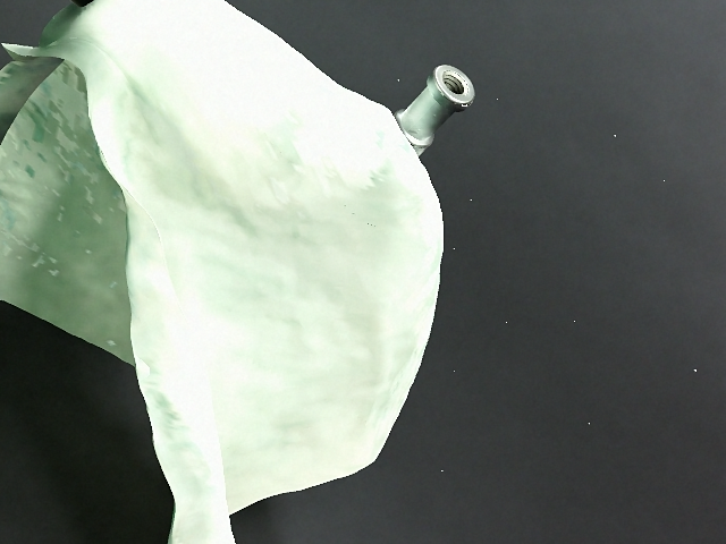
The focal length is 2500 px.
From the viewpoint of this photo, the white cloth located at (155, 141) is 29.3 inches away.
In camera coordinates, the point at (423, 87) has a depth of 40.1 inches.
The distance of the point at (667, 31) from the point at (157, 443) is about 16.1 inches.
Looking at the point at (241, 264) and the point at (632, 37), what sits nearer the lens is the point at (241, 264).
